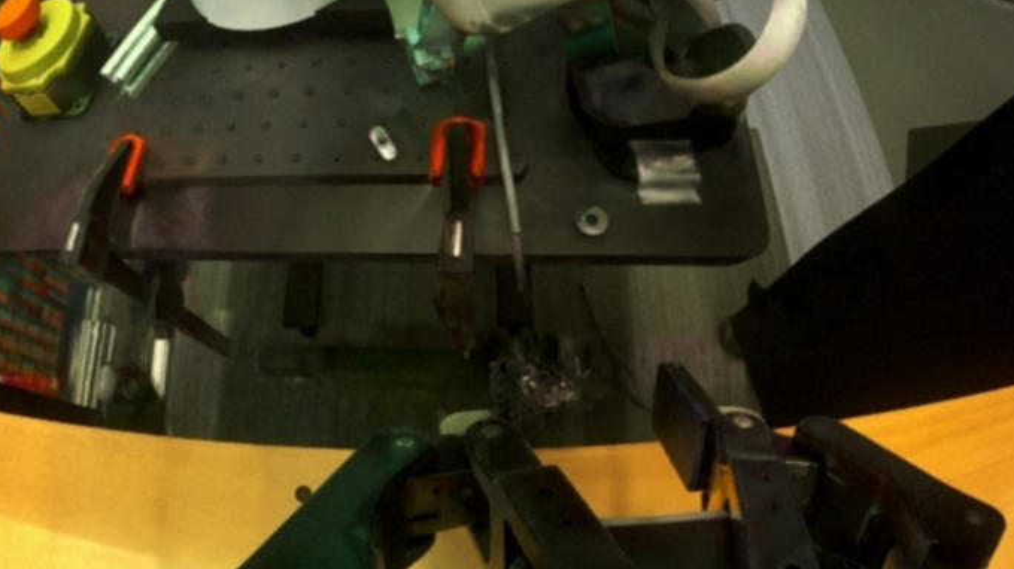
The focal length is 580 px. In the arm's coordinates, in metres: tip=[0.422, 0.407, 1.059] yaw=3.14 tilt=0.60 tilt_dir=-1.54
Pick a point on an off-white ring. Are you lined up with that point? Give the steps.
Off-white ring: at (729, 79)
Going straight down, the gripper lands at: (502, 465)
Gap right in the picture ≈ 0.083 m
Gap up in the picture ≈ 0.142 m
Picture right, in the arm's axes = (cos(yaw), sin(yaw)) = (cos(3.14), sin(3.14)) = (-1.000, 0.002)
Picture up, in the arm's axes = (-sin(yaw), cos(yaw)) = (-0.002, -1.000)
Move = gap right × picture right + gap up × picture up = 0.083 × (-1.000, 0.002) + 0.142 × (-0.002, -1.000) = (-0.083, -0.142) m
Target = tip + move = (0.422, 0.407) + (-0.083, -0.142) = (0.339, 0.265) m
Length of the move = √((-0.083)² + (-0.142)²) = 0.164 m
Lined up (within 0.02 m)? 0.164 ≥ 0.02, so no
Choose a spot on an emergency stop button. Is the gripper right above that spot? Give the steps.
Emergency stop button: at (46, 55)
Going straight down, the gripper lands at: (502, 465)
Gap right in the picture ≈ -0.353 m
Gap up in the picture ≈ 0.228 m
Picture right, in the arm's axes = (cos(yaw), sin(yaw)) = (cos(3.14), sin(3.14)) = (-1.000, 0.002)
Picture up, in the arm's axes = (-sin(yaw), cos(yaw)) = (-0.002, -1.000)
Move = gap right × picture right + gap up × picture up = -0.353 × (-1.000, 0.002) + 0.228 × (-0.002, -1.000) = (0.353, -0.229) m
Target = tip + move = (0.422, 0.407) + (0.353, -0.229) = (0.775, 0.178) m
Length of the move = √(0.353² + (-0.229)²) = 0.421 m
Lined up (within 0.02 m)? 0.421 ≥ 0.02, so no
